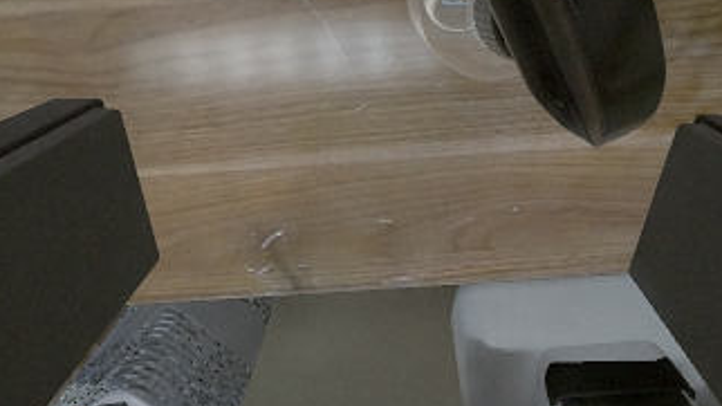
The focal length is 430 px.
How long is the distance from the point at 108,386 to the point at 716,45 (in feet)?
3.255

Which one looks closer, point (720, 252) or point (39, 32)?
point (720, 252)

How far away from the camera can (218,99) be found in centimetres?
27.3

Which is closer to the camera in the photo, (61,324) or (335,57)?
(61,324)

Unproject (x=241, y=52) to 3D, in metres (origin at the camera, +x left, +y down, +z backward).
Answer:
(0.071, -0.091, -0.258)

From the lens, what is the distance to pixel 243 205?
0.308 m

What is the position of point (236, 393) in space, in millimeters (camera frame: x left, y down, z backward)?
(260, 399, -984)

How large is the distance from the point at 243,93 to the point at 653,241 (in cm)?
24.9

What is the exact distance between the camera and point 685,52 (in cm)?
24.4

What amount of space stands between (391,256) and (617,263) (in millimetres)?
170

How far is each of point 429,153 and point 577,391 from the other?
0.386m

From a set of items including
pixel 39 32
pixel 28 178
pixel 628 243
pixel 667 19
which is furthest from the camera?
pixel 628 243

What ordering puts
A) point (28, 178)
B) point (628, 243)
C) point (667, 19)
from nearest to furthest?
point (28, 178), point (667, 19), point (628, 243)

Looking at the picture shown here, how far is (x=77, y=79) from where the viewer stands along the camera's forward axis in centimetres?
27.1

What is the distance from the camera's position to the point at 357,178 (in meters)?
0.294

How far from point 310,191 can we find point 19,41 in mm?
193

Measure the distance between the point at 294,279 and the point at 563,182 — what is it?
0.680ft

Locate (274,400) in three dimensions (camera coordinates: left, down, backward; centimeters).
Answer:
(31.2, 72.2, -171.0)

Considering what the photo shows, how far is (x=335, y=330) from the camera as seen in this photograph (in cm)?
153.6

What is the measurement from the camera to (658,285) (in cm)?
6.2

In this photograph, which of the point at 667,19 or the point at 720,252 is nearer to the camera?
the point at 720,252

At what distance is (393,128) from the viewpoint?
27.6 centimetres

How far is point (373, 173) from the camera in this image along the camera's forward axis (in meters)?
0.292
